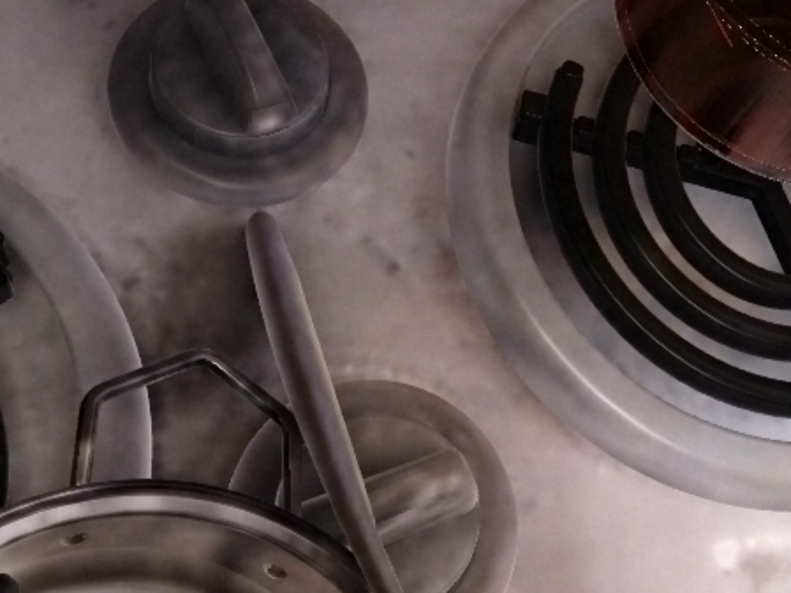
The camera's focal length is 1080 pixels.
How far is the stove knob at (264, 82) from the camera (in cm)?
21.8
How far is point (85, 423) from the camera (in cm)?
16.3
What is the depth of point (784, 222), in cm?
22.7
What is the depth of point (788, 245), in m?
0.225
